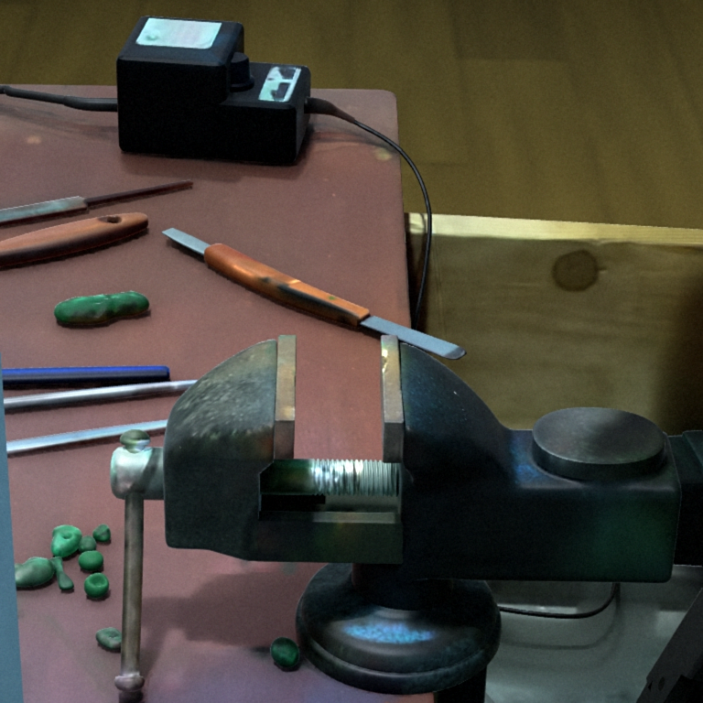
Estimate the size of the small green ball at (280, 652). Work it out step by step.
Actual size ≈ 1.1 cm
Endpoints: (270, 652), (299, 652)
Size in the image = 299 - 270 = 29 px
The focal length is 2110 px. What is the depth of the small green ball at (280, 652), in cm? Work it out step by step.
Distance from the camera = focal length * actual size / size in the image = 2110 * 1.1 / 29 = 80.0 cm
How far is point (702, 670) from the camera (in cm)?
84.8
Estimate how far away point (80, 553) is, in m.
0.821
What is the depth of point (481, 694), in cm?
78.3
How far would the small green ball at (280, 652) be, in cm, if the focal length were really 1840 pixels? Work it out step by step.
Distance from the camera = focal length * actual size / size in the image = 1840 * 1.1 / 29 = 69.8 cm
